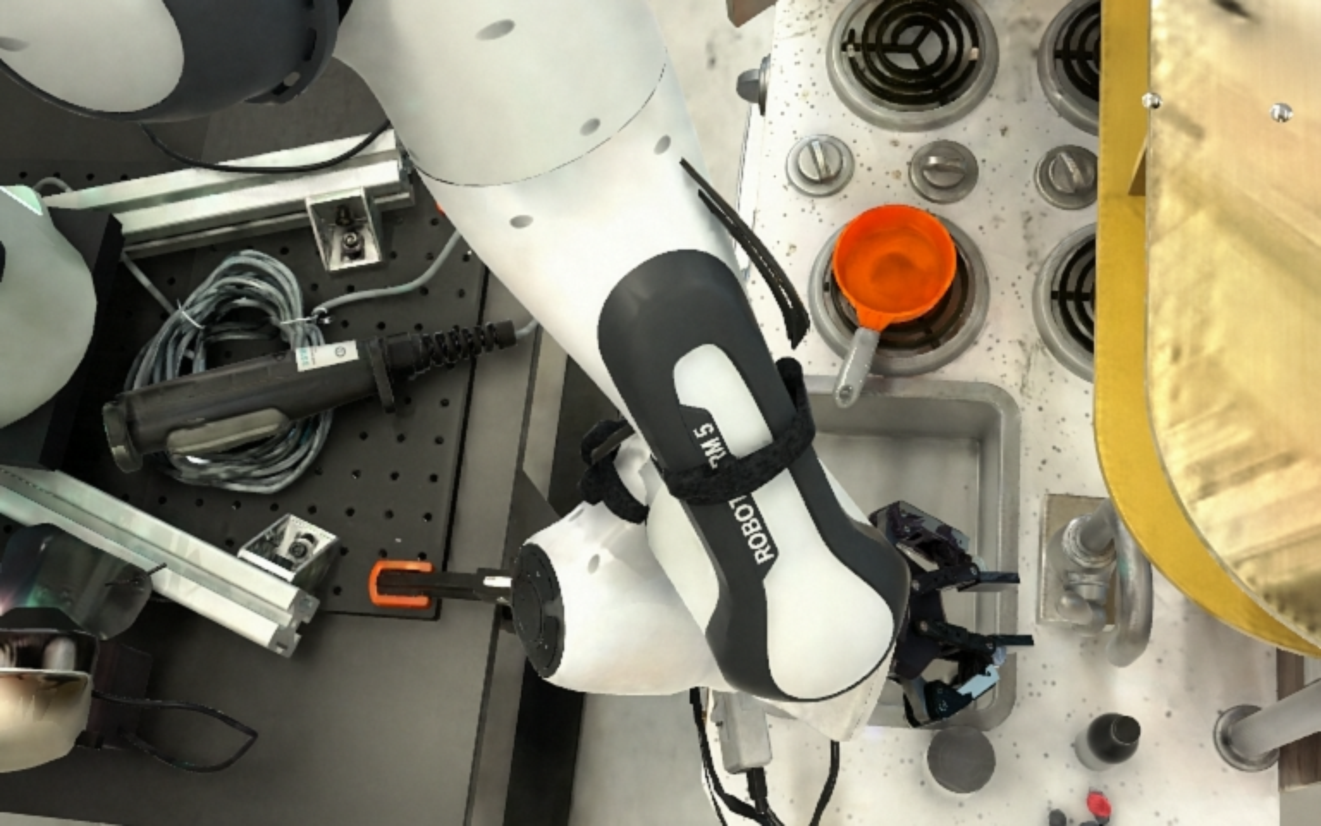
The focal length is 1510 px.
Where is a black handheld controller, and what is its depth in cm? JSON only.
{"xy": [155, 424], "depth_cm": 92.1}
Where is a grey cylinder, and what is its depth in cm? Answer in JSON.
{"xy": [957, 761], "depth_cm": 96.8}
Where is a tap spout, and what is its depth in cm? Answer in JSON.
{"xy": [1132, 594], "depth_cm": 86.2}
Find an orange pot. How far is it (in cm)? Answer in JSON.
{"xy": [884, 267], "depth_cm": 112.4}
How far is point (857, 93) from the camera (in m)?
1.182
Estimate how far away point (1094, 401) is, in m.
0.844
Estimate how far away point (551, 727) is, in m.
1.597
